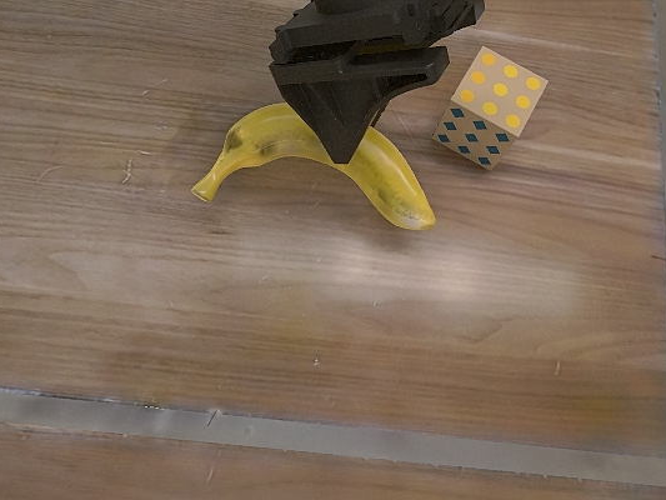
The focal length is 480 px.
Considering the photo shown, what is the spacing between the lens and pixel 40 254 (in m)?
0.353

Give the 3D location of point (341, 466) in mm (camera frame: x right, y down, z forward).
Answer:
(6, 145, 323)

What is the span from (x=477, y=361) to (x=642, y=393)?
0.125 metres

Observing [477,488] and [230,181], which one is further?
[230,181]

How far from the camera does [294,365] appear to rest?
13.38 inches

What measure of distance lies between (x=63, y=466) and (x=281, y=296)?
17.5cm

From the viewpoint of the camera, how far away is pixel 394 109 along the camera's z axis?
1.318 feet

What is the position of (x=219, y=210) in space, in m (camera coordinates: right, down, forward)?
(-0.086, -0.030, 0.369)

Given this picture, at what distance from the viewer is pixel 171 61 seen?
1.322ft

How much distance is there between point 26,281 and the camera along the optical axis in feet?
1.138

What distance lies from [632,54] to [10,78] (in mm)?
532

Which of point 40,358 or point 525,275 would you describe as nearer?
point 40,358

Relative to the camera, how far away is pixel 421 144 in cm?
39.4

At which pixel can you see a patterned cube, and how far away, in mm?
[487, 101], 343 mm

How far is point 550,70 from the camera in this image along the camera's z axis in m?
0.421

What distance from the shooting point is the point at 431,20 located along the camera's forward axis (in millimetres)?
232

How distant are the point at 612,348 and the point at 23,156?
0.467 metres

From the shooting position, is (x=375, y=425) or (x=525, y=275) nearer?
(x=375, y=425)

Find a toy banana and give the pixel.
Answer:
(255, 143)
